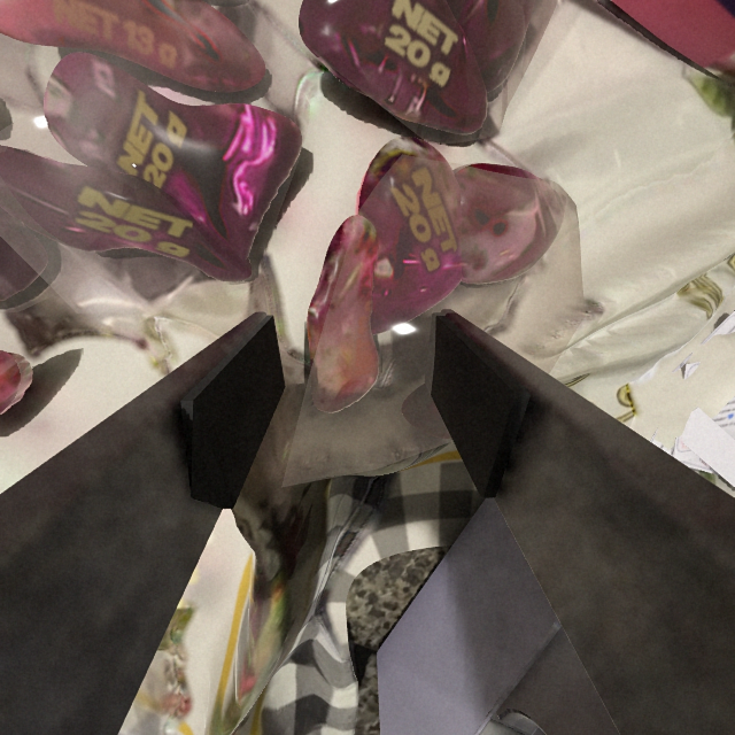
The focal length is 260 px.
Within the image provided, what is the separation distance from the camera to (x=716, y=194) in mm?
138

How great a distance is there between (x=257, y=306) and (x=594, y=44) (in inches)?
8.35

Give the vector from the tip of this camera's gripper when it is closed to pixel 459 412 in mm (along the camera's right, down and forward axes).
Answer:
(29, 18, -27)

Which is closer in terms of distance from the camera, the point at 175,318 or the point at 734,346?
the point at 175,318

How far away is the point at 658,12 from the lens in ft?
0.40

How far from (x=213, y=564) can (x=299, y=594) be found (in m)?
0.05

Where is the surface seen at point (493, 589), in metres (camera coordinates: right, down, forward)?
(0.057, 0.100, 0.117)

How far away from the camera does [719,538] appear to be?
23mm

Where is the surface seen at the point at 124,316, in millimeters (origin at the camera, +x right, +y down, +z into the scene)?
(-113, -24, 121)

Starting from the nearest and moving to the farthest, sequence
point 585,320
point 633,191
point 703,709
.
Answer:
point 703,709 → point 585,320 → point 633,191

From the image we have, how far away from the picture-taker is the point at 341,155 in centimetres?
12.4

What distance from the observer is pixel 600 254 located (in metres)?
0.14

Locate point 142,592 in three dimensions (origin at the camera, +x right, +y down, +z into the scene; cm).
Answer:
(-3.0, 3.0, 3.5)

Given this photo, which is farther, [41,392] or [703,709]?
[41,392]

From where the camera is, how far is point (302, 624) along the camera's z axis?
0.444 ft

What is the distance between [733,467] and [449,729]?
8.40 inches

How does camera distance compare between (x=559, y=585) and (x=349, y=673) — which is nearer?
(x=559, y=585)

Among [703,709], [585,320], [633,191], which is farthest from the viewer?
[633,191]

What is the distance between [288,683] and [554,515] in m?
0.21

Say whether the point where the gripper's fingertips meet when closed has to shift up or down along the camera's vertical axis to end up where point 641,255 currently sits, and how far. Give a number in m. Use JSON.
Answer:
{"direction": "up", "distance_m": 0.048}

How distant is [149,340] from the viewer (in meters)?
0.12

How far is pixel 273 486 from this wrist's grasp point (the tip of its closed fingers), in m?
0.06

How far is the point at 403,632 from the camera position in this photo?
0.478 feet

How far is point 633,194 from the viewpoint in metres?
0.14

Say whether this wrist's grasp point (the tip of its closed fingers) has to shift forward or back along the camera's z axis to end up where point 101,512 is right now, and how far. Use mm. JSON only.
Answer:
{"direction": "back", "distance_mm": 66}

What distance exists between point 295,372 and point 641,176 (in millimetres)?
211

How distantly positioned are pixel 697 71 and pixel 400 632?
342 mm
